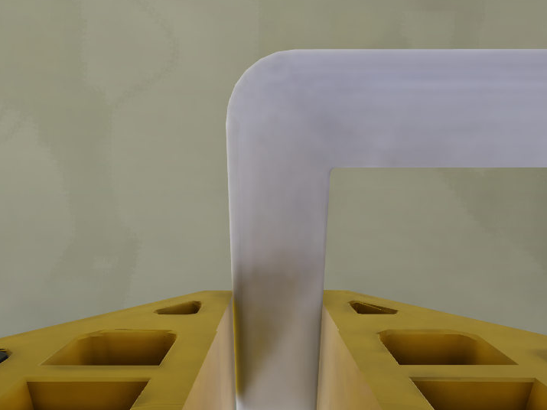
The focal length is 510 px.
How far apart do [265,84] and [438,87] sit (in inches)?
0.75

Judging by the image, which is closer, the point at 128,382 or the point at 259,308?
the point at 128,382

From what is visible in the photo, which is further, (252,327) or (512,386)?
(252,327)

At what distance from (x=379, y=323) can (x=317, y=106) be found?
0.086ft

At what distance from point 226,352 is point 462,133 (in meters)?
0.040

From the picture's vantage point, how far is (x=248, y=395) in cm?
7.6

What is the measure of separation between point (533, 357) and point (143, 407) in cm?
3.7

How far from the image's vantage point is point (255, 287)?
67 mm

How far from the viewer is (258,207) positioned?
0.203 feet

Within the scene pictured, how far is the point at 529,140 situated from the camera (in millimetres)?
58

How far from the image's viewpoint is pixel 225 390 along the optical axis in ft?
0.219

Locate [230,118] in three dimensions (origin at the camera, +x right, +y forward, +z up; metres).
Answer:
(-0.005, 0.059, 0.010)

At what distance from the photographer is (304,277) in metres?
0.066

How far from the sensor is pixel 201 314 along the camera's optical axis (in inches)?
2.48

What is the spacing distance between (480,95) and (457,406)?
3.3 cm

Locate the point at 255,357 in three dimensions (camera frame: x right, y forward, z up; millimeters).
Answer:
(-3, 73, -22)

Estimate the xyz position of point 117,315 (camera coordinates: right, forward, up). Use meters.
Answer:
(-0.019, 0.063, -0.014)

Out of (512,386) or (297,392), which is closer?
(512,386)

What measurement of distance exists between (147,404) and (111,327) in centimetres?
2.1

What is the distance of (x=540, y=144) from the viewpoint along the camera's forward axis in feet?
0.191

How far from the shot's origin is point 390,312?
66 millimetres
